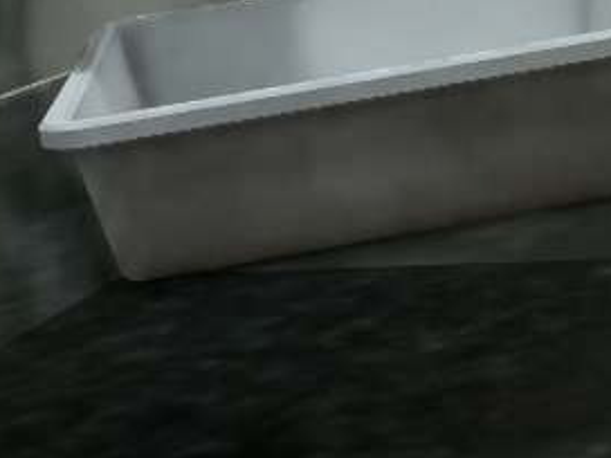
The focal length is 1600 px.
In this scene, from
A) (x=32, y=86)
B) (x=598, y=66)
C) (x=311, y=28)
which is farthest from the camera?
(x=32, y=86)

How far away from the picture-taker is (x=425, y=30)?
0.761 m

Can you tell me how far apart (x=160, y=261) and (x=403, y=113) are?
89mm

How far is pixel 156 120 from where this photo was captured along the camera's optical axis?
482mm

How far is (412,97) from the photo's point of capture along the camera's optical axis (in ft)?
1.616

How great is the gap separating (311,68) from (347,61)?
0.017m

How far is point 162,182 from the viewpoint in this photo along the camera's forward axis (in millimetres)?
497

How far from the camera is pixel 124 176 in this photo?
19.49 inches

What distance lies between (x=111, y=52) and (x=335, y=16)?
4.66 inches

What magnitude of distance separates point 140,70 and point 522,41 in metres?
0.181

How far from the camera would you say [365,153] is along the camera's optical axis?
0.499 metres

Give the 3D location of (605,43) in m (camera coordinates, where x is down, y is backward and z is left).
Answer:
(-0.057, -0.484, -0.091)

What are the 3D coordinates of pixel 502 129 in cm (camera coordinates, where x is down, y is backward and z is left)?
(-3.1, -49.9, -6.2)

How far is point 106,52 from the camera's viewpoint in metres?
0.676

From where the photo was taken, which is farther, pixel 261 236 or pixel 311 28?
pixel 311 28

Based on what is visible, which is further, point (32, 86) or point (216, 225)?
point (32, 86)

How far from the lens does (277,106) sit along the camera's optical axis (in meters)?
0.483
